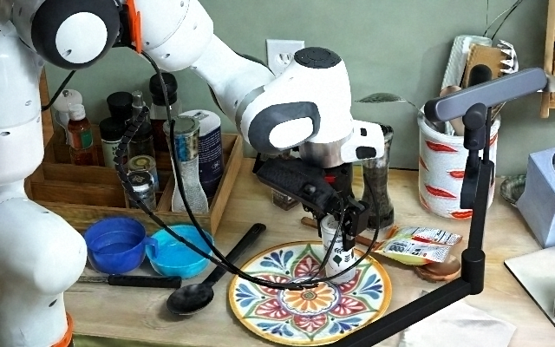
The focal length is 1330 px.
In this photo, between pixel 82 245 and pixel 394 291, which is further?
pixel 394 291

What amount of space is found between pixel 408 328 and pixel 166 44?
636 millimetres

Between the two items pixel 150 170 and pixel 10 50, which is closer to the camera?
pixel 10 50

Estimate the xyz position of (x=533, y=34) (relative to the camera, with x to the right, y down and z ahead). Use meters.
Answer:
(0.439, -0.238, 2.281)

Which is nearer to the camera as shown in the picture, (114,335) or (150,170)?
(114,335)

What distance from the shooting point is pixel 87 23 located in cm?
164.0

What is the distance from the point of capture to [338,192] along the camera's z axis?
2.07 m

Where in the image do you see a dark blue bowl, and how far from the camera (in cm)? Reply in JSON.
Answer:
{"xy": [115, 245], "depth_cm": 233.3}

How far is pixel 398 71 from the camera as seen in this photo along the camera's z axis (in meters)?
2.38

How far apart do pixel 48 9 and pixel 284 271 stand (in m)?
0.77

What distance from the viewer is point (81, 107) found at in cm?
242.8

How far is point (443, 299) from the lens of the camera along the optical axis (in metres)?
1.56

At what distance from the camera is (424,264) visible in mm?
2222

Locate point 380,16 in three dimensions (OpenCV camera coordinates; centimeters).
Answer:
(17.9, -27.3, 232.2)

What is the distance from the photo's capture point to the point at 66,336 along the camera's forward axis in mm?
1916

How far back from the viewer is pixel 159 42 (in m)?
1.77

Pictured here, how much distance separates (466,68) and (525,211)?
0.881 feet

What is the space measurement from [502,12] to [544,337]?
1.837ft
